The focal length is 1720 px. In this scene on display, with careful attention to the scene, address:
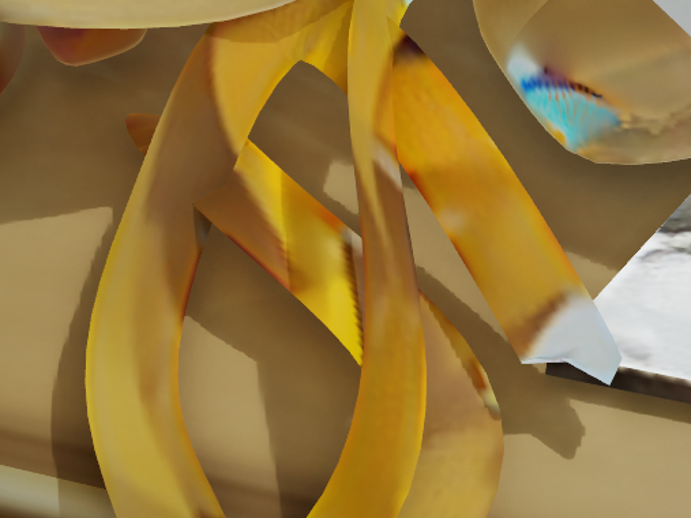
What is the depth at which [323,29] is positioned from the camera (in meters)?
0.338

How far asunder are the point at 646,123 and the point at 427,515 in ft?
0.332

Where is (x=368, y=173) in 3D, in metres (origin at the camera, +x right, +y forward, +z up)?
(0.004, 0.303, 0.015)

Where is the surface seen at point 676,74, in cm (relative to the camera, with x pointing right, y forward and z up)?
(6.8, 34.9, 3.8)

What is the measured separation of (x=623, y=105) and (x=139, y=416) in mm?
119

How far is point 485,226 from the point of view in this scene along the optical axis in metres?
0.312

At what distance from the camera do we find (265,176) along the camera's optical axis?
331mm

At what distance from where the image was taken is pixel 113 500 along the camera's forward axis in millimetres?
279

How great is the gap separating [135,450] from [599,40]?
0.135 meters

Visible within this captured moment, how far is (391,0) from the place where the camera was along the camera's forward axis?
34.1 centimetres

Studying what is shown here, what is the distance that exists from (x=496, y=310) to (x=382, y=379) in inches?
1.32

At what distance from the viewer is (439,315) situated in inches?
12.29

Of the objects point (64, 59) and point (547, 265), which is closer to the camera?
point (547, 265)

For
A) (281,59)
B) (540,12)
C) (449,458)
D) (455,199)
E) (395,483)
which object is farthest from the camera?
(540,12)

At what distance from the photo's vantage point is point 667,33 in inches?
14.09

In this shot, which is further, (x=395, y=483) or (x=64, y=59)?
(x=64, y=59)

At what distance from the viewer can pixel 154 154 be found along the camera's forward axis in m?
0.319
